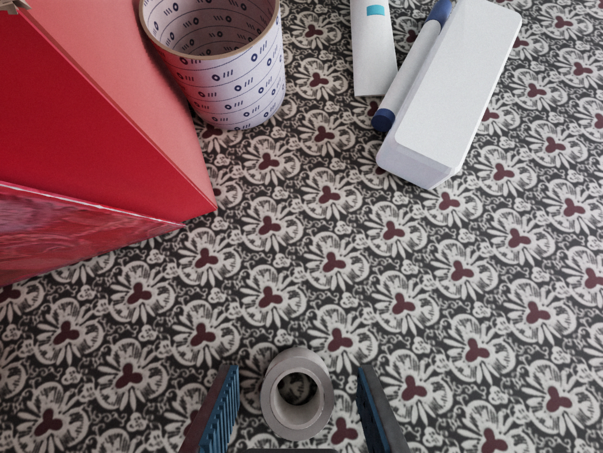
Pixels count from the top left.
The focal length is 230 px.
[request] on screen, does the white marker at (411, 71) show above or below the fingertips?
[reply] Above
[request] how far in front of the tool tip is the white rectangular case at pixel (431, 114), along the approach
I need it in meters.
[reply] 0.04 meters
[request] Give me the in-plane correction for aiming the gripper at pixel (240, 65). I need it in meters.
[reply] Left by 0.03 meters, up by 0.17 meters
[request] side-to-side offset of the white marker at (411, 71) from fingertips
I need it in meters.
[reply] Right by 0.08 meters
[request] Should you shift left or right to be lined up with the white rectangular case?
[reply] Right
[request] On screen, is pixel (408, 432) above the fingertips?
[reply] No
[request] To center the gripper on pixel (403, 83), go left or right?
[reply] Right
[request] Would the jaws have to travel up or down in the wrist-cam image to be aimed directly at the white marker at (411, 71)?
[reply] Up
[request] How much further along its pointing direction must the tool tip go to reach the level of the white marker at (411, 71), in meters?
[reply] 0.07 meters
